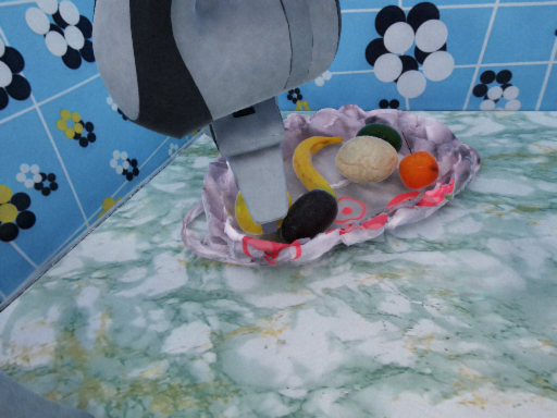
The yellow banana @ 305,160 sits 55.3 centimeters from the camera.
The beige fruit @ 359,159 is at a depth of 49.8 centimeters.
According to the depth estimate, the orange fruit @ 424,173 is 46.7 centimeters from the camera.
